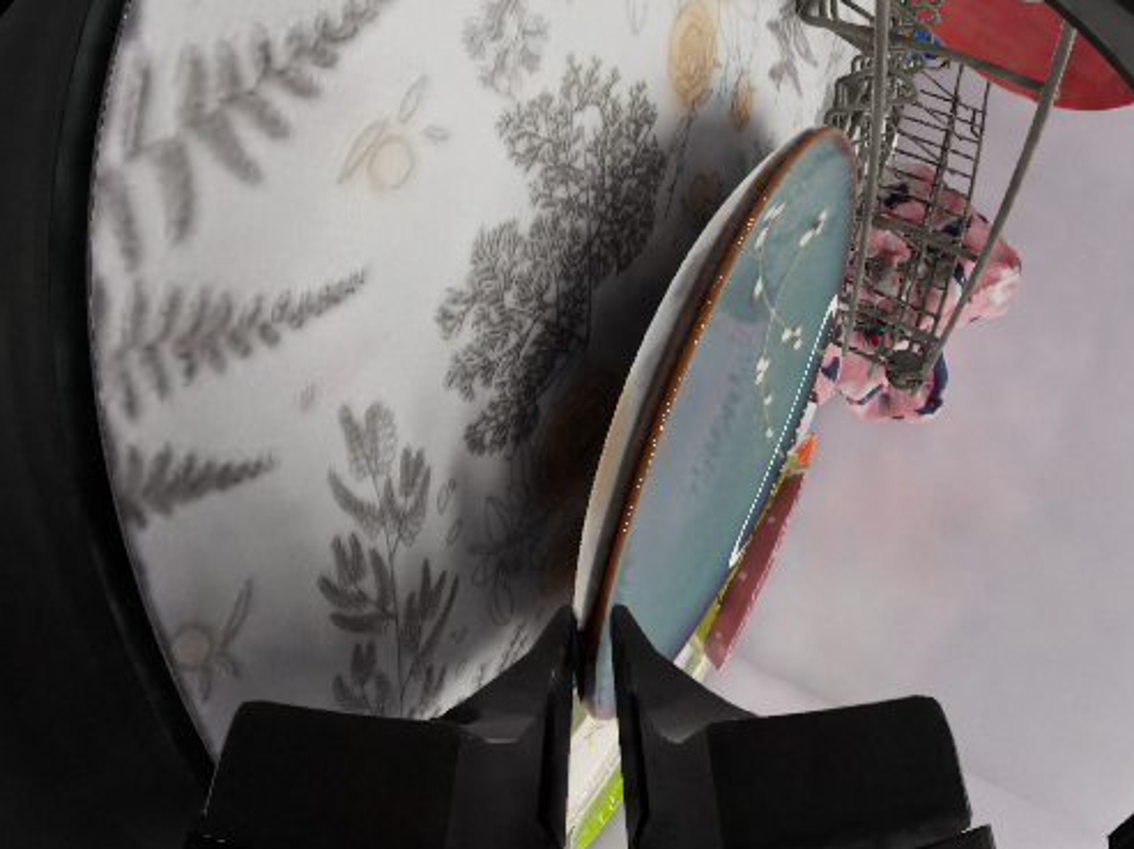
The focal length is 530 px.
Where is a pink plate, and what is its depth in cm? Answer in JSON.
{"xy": [767, 537], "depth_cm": 36.5}
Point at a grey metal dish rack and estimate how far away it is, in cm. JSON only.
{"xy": [912, 369], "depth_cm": 33.8}
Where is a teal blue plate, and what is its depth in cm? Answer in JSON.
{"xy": [778, 238], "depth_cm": 16.1}
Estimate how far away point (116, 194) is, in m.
0.030
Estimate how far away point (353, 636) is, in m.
0.091
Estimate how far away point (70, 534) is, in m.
0.039
